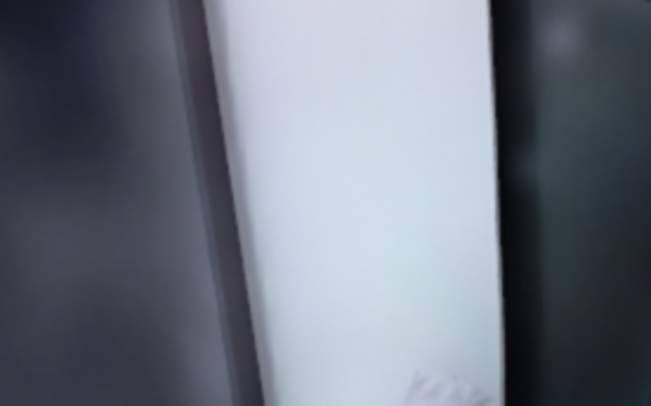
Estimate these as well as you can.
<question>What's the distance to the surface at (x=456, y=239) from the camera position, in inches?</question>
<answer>4.0 inches</answer>
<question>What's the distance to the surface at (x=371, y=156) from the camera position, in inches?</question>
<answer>4.1 inches</answer>
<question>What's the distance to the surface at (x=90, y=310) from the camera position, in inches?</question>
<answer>4.6 inches</answer>
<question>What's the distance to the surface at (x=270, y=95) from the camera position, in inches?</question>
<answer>4.2 inches</answer>
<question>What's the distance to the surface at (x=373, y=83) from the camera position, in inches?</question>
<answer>4.0 inches</answer>
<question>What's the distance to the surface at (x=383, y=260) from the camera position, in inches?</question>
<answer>4.2 inches</answer>
